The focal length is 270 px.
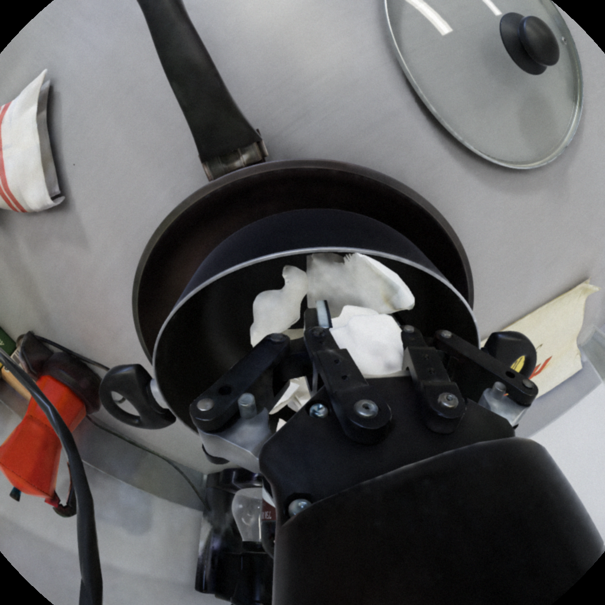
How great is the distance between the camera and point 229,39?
13.0 cm

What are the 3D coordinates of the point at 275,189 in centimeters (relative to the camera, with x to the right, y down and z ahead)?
(-2.1, -8.5, 19.1)

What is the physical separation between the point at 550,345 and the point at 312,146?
492 mm

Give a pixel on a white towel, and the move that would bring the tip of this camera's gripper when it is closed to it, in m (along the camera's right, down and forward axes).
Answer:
(32, 182), offset (-0.290, -0.123, -0.021)

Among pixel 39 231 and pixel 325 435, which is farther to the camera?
pixel 39 231

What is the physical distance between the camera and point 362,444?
6.6cm

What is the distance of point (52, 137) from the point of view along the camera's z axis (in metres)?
0.15

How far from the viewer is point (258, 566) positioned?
34.4 centimetres

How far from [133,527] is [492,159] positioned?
81.5 cm

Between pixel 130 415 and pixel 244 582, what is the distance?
454 mm

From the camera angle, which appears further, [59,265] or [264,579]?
[264,579]

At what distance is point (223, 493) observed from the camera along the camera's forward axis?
1.725 feet

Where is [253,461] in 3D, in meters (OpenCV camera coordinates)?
(-0.015, 0.048, 0.071)

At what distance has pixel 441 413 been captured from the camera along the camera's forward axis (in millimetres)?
64

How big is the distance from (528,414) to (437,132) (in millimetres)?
541

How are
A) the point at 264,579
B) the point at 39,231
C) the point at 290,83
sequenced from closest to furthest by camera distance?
the point at 290,83 < the point at 39,231 < the point at 264,579

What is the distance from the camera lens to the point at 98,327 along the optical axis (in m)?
0.28

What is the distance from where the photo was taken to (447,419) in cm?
6.3
